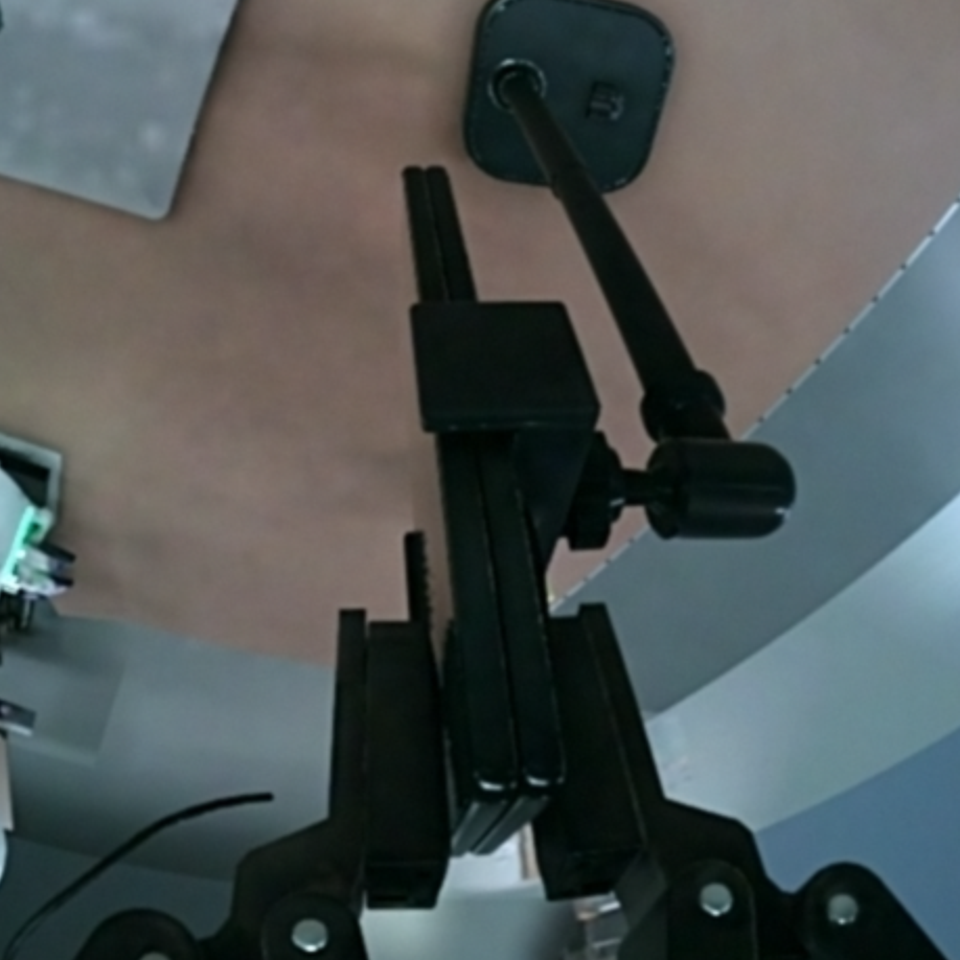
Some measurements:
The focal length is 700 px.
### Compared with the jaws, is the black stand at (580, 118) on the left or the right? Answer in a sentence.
To center on the black stand at (580, 118), the arm must translate right.

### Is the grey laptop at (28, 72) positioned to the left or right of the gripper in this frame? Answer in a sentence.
Compared with the jaws, the grey laptop at (28, 72) is off to the left.

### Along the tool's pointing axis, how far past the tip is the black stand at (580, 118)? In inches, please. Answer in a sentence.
The forward offset of the black stand at (580, 118) from the gripper's fingertips along the gripper's pointing direction is 13.4 inches.

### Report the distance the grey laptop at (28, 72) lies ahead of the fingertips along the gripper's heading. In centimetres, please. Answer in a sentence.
Ignoring sideways offset, the grey laptop at (28, 72) is ahead of the fingertips along the approach axis by 33.1 centimetres.

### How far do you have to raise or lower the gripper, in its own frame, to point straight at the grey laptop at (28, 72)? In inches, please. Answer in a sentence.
For the arm to point straight at the grey laptop at (28, 72), its up/down shift in the gripper's own frame is 4.2 inches up.

